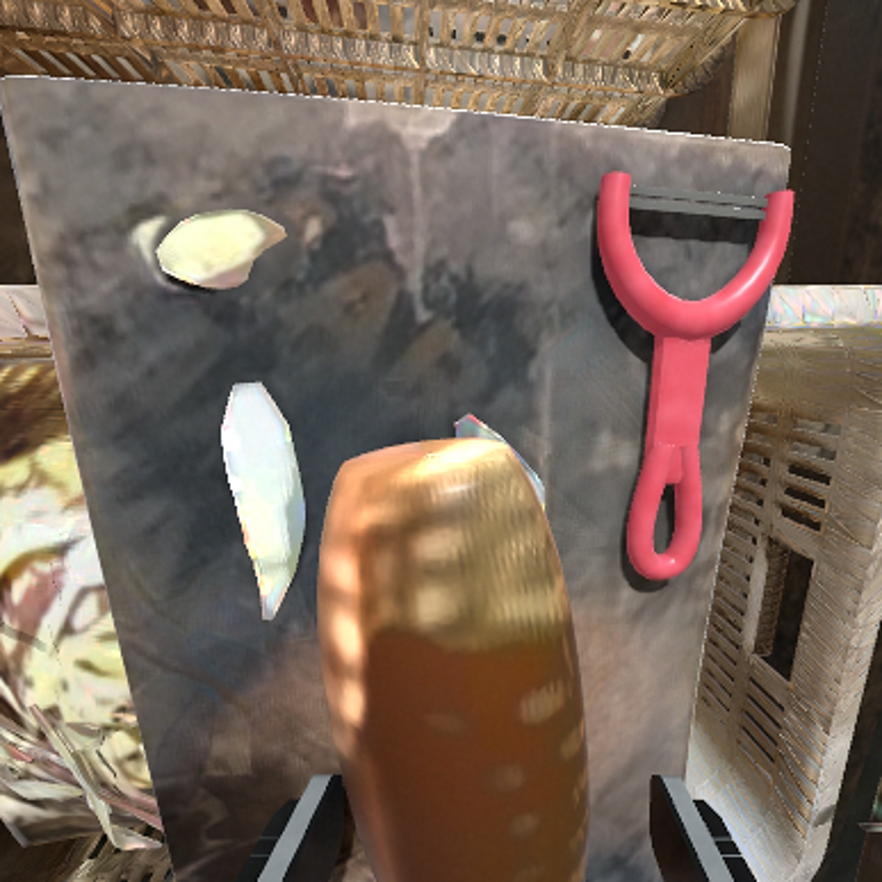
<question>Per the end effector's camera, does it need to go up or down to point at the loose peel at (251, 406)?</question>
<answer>up</answer>
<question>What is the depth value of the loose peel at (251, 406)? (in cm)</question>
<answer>approximately 12.6 centimetres</answer>
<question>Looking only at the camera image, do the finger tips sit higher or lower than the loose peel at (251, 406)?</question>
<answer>lower</answer>
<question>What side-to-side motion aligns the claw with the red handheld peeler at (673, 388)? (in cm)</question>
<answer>right 6.0 centimetres</answer>
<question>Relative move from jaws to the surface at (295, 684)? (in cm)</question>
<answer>left 7.1 centimetres, then up 1.4 centimetres, then forward 2.6 centimetres</answer>
